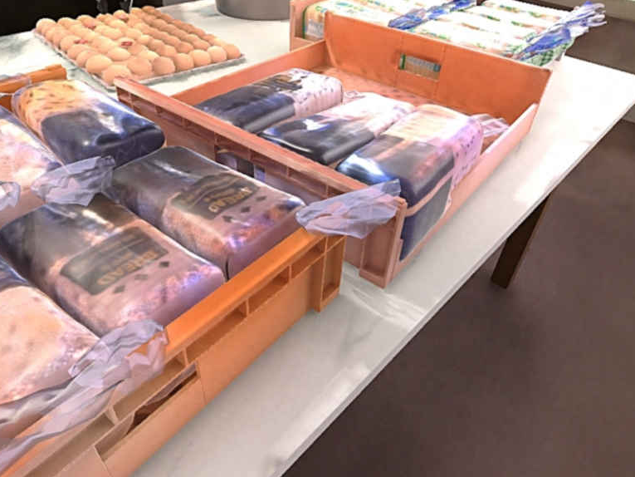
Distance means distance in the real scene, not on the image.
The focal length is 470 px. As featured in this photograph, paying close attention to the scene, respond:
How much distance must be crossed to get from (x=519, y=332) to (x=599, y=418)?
296 millimetres

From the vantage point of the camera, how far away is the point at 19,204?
471 mm

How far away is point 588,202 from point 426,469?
1443 mm

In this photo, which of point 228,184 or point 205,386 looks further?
point 228,184

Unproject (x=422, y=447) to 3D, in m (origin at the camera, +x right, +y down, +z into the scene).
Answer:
(0.251, 0.502, 1.124)

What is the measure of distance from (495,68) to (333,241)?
0.586m

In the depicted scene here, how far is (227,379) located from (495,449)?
943 millimetres

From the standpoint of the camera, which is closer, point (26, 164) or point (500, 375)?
point (26, 164)

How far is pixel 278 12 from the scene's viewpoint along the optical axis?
1.328 meters

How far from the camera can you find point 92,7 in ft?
6.396

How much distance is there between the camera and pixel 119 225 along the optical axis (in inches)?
16.99

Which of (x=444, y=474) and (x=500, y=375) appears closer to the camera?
(x=444, y=474)

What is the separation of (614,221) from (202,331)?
6.589 ft

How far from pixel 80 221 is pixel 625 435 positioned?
4.415 ft

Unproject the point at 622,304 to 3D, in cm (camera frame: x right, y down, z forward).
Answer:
(99.5, 21.6, 153.2)

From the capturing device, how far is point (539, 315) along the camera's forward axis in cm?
147.4

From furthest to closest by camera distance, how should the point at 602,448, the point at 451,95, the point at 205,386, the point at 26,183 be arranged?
the point at 602,448 > the point at 451,95 > the point at 26,183 > the point at 205,386

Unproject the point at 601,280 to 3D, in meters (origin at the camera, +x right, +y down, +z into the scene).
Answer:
(0.977, 0.144, 1.615)

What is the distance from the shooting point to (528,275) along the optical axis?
161.1 cm

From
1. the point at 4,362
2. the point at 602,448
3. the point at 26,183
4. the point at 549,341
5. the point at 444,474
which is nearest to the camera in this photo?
the point at 4,362

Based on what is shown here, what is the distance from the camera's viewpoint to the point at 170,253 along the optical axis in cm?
40.9

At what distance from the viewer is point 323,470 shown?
1.068 m

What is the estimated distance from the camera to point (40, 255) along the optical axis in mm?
401
